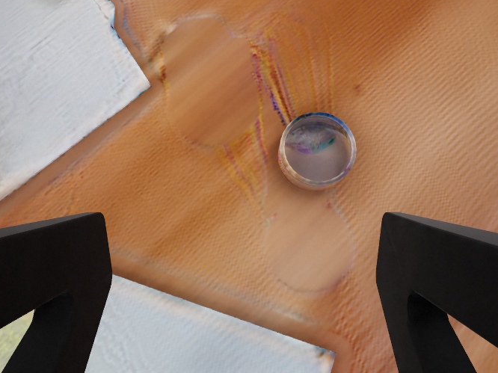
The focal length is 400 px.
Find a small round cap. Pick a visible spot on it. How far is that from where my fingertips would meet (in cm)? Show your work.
Where the fingertips would meet: pixel (243, 245), depth ≈ 7.2 cm
Small round cap: pixel (308, 144), depth ≈ 15.2 cm
Forward = object depth - fingertip depth = 15.2 - 7.2 = 8.0 cm
Right of the fingertips ≈ 2.2 cm
Down from the fingertips ≈ -2.1 cm
Total distance = √(forward² + right² + down²) = √(8.0² + 2.2² + (-2.1)²) = 8.6 cm
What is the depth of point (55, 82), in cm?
15.7
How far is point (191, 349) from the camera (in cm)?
13.3
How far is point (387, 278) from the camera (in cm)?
6.7
